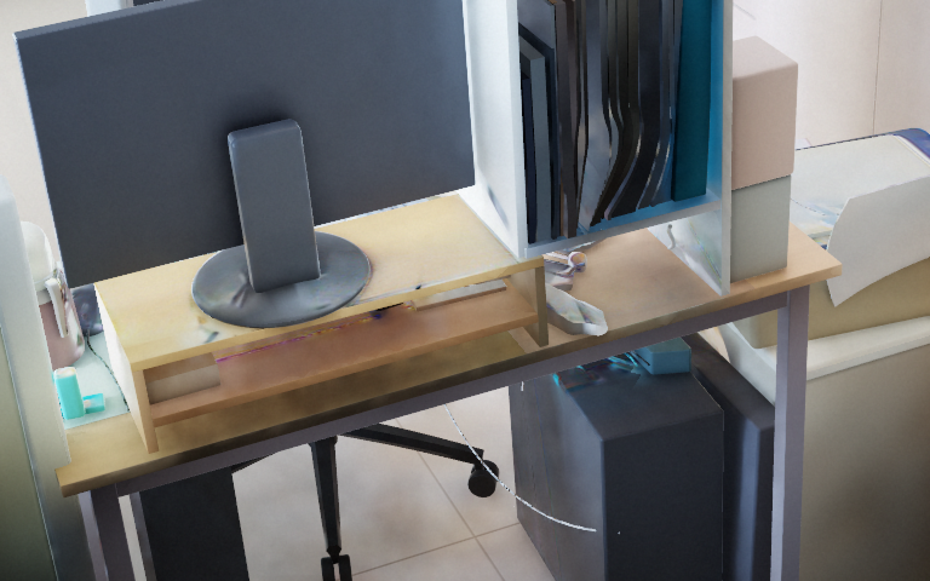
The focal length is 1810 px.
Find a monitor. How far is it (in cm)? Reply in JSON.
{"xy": [356, 133], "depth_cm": 205.4}
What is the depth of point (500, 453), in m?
3.229
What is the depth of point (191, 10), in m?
1.910
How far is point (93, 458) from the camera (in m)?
2.043
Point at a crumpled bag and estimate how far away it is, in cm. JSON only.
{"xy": [569, 310], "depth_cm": 218.9}
